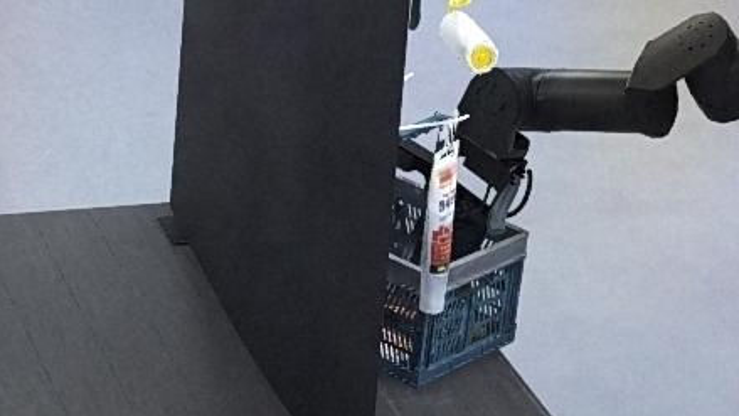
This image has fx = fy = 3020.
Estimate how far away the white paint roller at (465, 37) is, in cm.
345.1
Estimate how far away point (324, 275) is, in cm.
346.8
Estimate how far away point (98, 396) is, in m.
3.619
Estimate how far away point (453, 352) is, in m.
3.744
